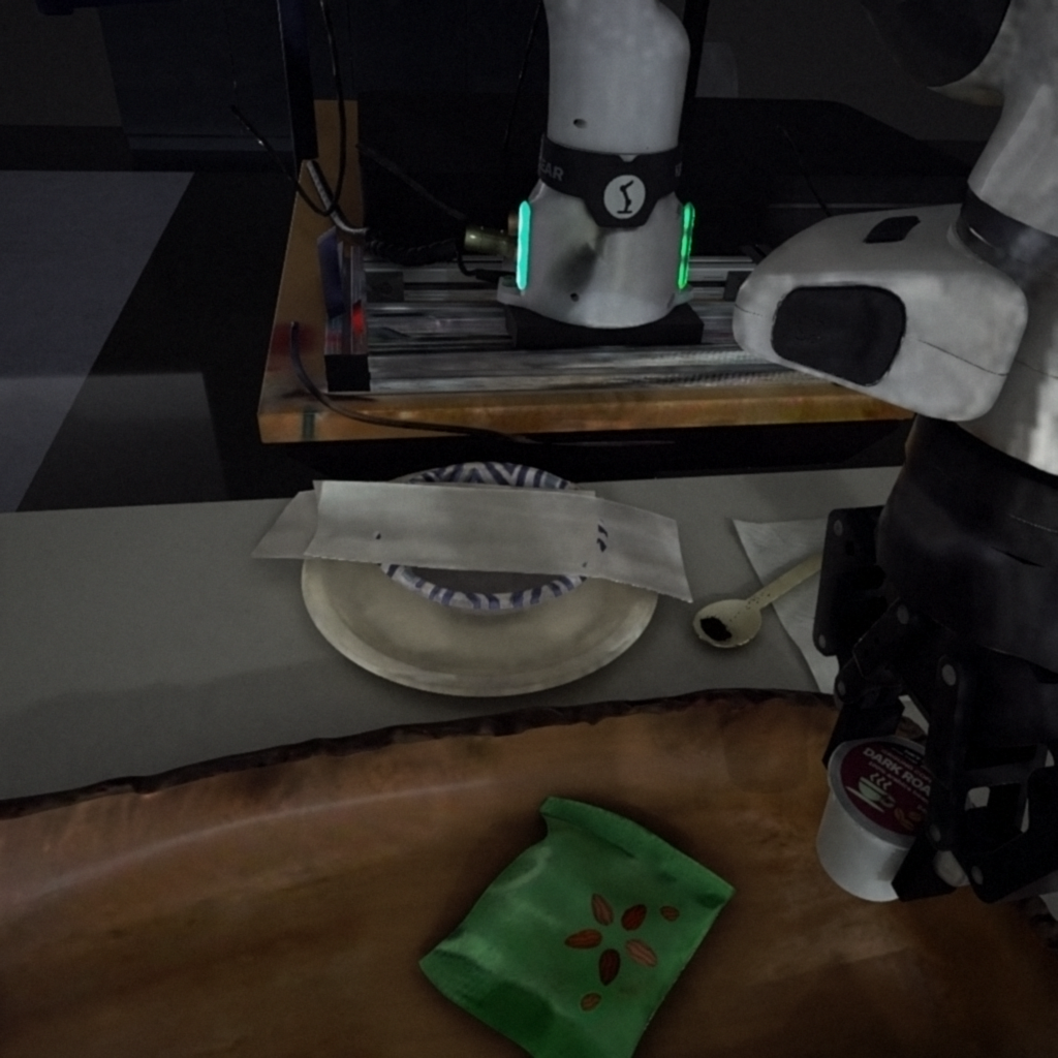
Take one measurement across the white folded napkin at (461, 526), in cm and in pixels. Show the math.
Real size: about 23.2 cm
Edge pixels: (318, 509), (680, 554)
Size in the image = sqrt((680 - 318)^2 + (554 - 509)^2) = 365 px
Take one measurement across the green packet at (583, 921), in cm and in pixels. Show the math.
Real size: about 10.3 cm
Edge pixels: (507, 1036), (645, 828)
Size in the image = sqrt((645 - 507)^2 + (1036 - 828)^2) = 250 px
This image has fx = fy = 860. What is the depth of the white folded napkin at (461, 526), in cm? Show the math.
Distance from the camera = focal length * real size / size in the image = 860 * 23.2 / 365 = 54.7 cm
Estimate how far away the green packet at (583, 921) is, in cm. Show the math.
Distance from the camera = focal length * real size / size in the image = 860 * 10.3 / 250 = 35.4 cm
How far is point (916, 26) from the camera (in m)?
0.210
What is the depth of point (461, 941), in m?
0.336
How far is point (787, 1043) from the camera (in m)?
0.322
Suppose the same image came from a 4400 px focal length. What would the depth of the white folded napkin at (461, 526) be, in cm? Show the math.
Distance from the camera = focal length * real size / size in the image = 4400 * 23.2 / 365 = 279.7 cm
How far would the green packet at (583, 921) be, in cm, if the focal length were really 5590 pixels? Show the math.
Distance from the camera = focal length * real size / size in the image = 5590 * 10.3 / 250 = 230.3 cm
